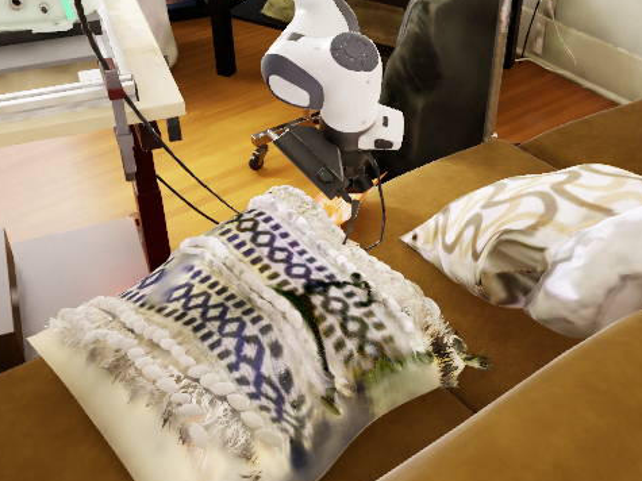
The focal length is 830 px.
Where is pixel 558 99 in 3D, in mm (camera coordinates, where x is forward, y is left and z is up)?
(2777, -801, 476)

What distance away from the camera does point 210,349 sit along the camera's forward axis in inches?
42.24

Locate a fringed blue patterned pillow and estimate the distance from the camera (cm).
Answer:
[242,415], 99.2 cm

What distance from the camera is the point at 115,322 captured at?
3.807ft

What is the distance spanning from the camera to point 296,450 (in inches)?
39.84

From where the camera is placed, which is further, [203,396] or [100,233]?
[100,233]

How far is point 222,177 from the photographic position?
2.444 metres

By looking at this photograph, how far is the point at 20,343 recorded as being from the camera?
1.705 metres

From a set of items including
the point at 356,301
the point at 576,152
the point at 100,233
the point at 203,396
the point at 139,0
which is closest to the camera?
the point at 203,396

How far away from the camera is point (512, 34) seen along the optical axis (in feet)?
9.287

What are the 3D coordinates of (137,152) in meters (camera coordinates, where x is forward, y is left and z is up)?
(1.654, 0.363, 0.175)

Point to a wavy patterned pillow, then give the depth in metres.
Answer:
(465, 238), 1.216 metres

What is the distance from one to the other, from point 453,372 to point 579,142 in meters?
0.779

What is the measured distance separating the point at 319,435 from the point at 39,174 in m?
1.712

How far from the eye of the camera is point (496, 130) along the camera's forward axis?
103.47 inches

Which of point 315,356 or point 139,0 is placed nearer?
point 315,356

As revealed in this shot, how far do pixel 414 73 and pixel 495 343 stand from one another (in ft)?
2.070

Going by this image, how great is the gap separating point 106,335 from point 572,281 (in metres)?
0.606

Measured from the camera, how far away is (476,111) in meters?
1.862

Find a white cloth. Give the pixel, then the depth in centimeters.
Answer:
[626,279], 94.8 centimeters
